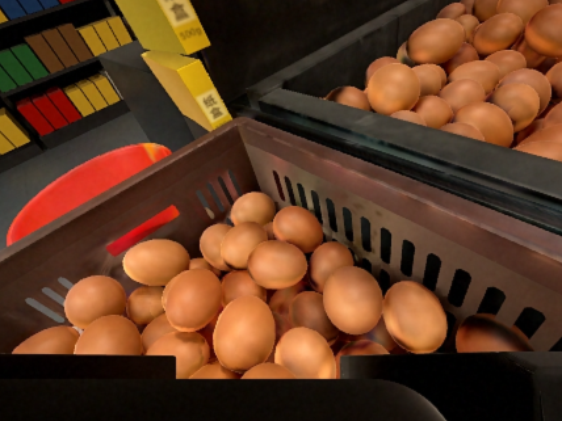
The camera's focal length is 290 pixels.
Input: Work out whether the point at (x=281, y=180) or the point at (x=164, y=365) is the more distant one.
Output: the point at (x=281, y=180)
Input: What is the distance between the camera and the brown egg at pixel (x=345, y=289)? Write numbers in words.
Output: nineteen centimetres
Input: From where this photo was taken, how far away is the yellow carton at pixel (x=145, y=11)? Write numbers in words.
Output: twenty-seven centimetres
